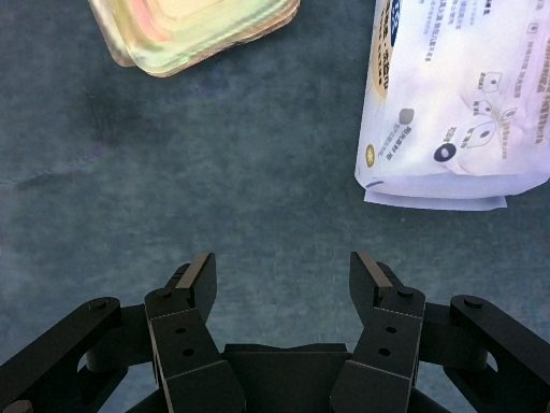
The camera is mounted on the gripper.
In the gripper frame, the vertical correction needed to align with the spot at (190, 22) is thirteen centimetres up.
The side of the gripper that the spot at (462, 134) is on is the right.
To center on the spot at (190, 22), the arm must translate left.
The off-center distance of the spot at (427, 79) from the gripper centerline is eight centimetres to the right.
The approach-axis offset between the TCP and the spot at (427, 79) is six centimetres.
